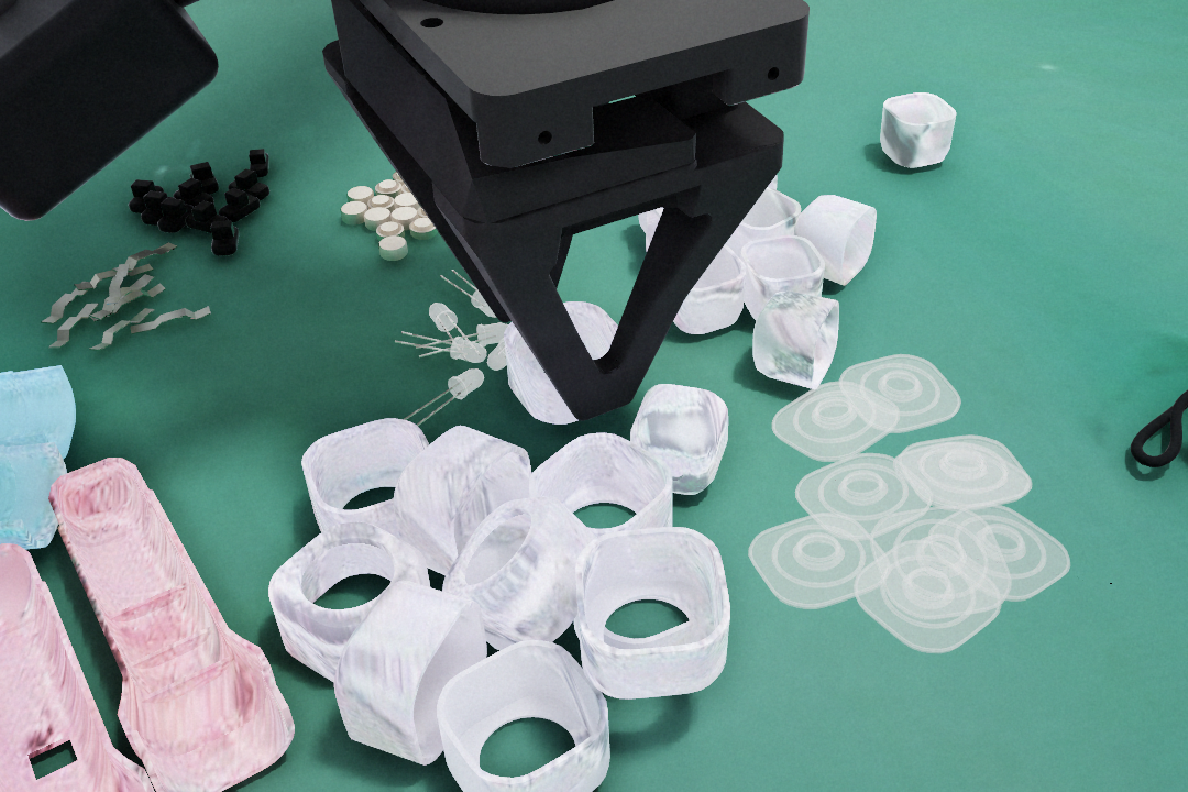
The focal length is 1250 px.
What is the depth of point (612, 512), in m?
0.28
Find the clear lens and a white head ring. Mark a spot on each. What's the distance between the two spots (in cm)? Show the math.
Clear lens: pixel (856, 415), depth: about 29.0 cm
White head ring: pixel (501, 688), depth: about 23.1 cm
Gap across the image: about 8.9 cm
Depth gap = 29.0 - 23.1 = 5.9 cm
Straight-line distance = sqrt(gap across the image^2 + depth gap^2) = sqrt(8.9^2 + 5.9^2) = 10.7 cm
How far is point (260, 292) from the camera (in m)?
0.34
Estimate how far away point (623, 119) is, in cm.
23.7
